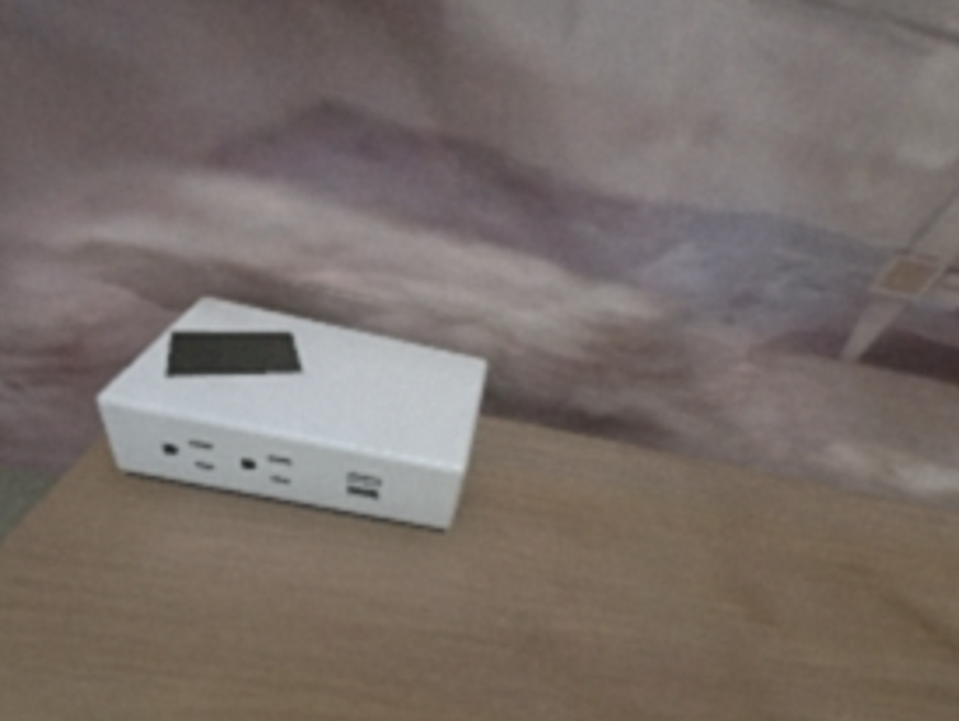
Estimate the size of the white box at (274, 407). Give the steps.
True size ≈ 13.8 cm
Opposite edges: (119, 376), (471, 447)
Size in pixels = √((471 - 119)² + (447 - 376)²) = 359 px
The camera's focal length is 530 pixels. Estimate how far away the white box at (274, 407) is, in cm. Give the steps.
Depth = focal length · true size / size in pixels = 530 · 13.8 / 359 = 20.4 cm
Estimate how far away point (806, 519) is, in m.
0.303
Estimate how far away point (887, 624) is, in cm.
26.3
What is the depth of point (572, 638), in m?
0.219
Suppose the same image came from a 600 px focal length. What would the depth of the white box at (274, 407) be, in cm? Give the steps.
Depth = focal length · true size / size in pixels = 600 · 13.8 / 359 = 23.1 cm
